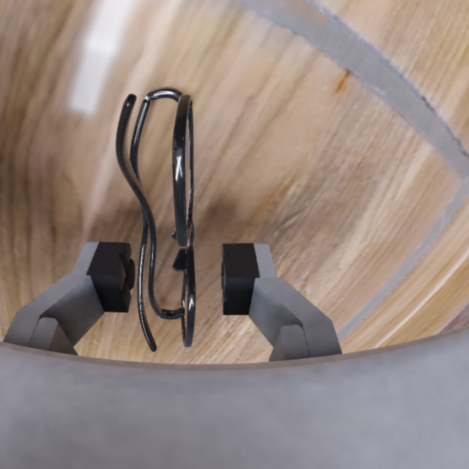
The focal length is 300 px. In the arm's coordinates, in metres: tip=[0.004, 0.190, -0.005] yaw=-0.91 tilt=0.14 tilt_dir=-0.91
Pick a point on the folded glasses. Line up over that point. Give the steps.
Folded glasses: pixel (184, 131)
Going straight down, the gripper lands at: (170, 183)
Error right in the picture ≈ 0.004 m
Error up in the picture ≈ 0.038 m
Picture right, in the arm's axes = (cos(yaw), sin(yaw)) = (cos(-0.91), sin(-0.91)) = (0.614, -0.790)
Picture up, in the arm's axes = (-sin(yaw), cos(yaw)) = (0.790, 0.614)
Move = error right × picture right + error up × picture up = 0.004 × (0.614, -0.790) + 0.038 × (0.790, 0.614) = (0.032, 0.020) m
Target = tip + move = (0.004, 0.190) + (0.032, 0.020) = (0.036, 0.210) m
Distance to move = √(0.032² + 0.020²) = 0.038 m
Lined up before moving (within 0.02 m)? 0.038 ≥ 0.02, so no
